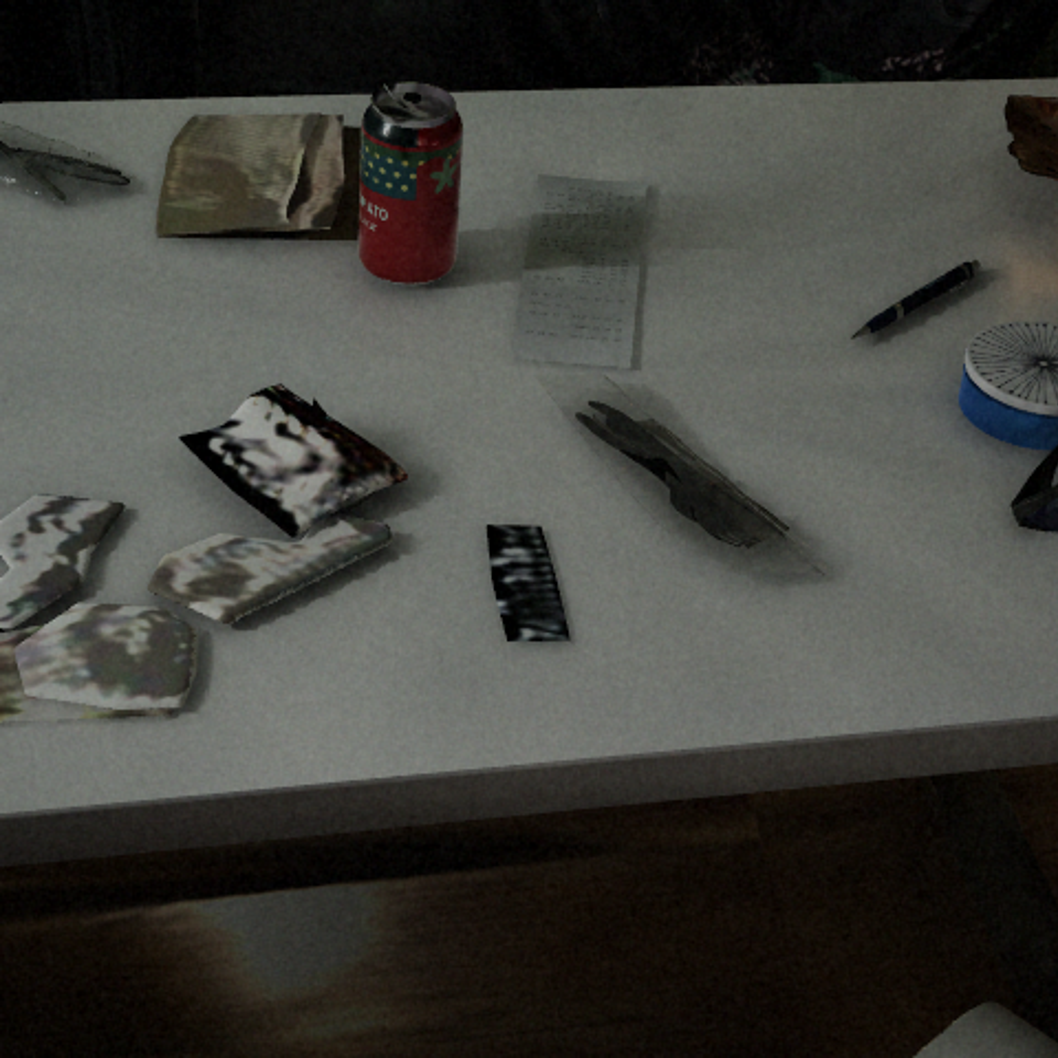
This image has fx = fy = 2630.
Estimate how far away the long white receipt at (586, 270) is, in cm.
178.4
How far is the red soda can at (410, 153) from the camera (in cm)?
171.0
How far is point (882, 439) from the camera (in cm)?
165.5
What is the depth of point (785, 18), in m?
2.453
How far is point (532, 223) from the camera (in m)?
1.827
